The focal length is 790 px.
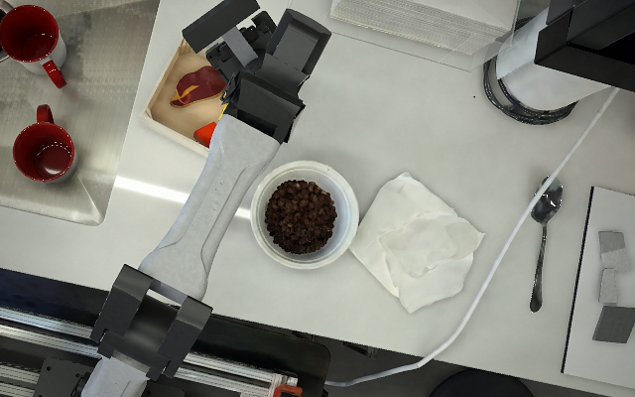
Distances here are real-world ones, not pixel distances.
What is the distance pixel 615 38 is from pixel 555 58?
5.9 cm

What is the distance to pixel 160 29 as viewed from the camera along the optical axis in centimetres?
116.5

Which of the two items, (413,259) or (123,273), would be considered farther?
(413,259)

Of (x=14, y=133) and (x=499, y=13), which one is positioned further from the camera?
(x=14, y=133)

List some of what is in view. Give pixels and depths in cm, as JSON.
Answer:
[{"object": "white cable", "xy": [493, 268], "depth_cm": 115.4}, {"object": "crumpled white napkin", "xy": [395, 243], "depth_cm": 119.5}, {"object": "white bowl", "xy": [327, 183], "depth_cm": 115.7}]

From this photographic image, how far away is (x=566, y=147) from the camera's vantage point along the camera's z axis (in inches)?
49.75

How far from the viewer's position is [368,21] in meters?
1.189

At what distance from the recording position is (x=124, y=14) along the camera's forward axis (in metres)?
1.324

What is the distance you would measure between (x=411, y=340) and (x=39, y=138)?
2.154 ft

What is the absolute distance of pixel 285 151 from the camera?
46.59 inches

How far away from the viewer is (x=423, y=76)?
4.039 feet

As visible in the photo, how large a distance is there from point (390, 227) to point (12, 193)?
23.91 inches

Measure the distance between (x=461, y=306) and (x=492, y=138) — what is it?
0.267 metres

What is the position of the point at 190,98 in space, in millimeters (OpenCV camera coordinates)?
(-184, -145, 1150)

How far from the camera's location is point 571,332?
4.049ft

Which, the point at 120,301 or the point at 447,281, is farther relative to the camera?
the point at 447,281

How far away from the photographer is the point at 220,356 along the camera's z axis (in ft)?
3.885

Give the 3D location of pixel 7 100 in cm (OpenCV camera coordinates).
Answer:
(-50.4, -15.9, 128.7)
